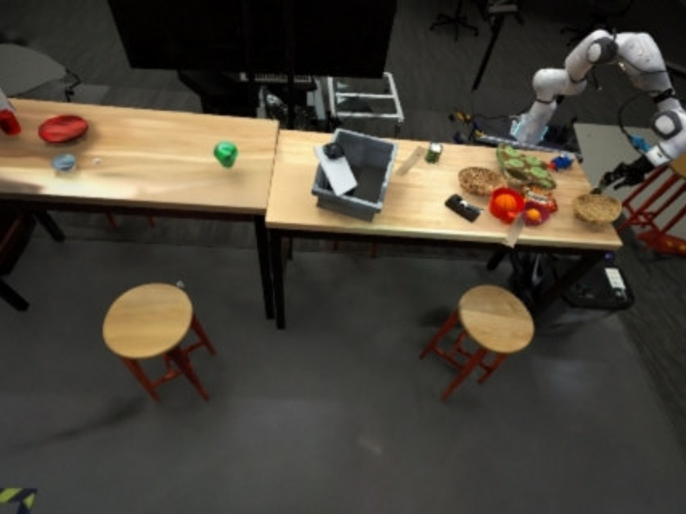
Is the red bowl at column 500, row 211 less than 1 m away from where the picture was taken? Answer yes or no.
no

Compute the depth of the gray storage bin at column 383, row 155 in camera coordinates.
1.7 m

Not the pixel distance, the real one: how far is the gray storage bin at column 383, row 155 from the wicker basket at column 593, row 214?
1.0 m

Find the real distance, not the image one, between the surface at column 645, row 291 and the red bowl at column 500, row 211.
2.0 m

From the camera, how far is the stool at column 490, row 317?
1.8 m

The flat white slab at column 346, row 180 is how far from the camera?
1.6 m

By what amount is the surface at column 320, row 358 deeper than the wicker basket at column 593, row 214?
0.5 m

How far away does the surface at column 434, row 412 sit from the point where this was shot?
2.1 m

